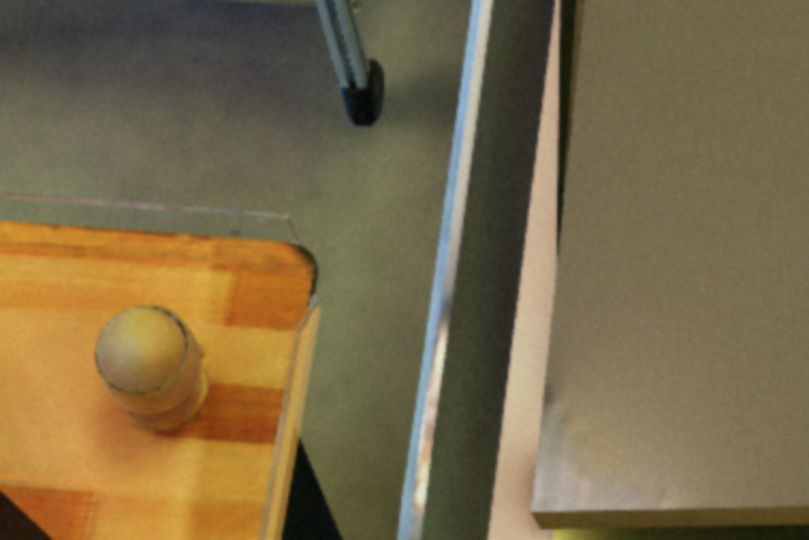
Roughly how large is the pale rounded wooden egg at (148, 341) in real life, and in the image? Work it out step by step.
Actual size ≈ 4.1 cm
Edge pixels: (109, 381), (172, 318)
Apparent size = √((172 - 109)² + (381 - 318)²) = 89 px
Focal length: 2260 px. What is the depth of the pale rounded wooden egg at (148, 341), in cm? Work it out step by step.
Distance from the camera = focal length · actual size / apparent size = 2260 · 4.1 / 89 = 104.1 cm
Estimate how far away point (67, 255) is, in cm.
116.3
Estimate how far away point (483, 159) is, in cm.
126.1
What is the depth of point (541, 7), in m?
1.44
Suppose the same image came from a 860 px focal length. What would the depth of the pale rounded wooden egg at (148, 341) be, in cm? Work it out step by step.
Distance from the camera = focal length · actual size / apparent size = 860 · 4.1 / 89 = 39.6 cm
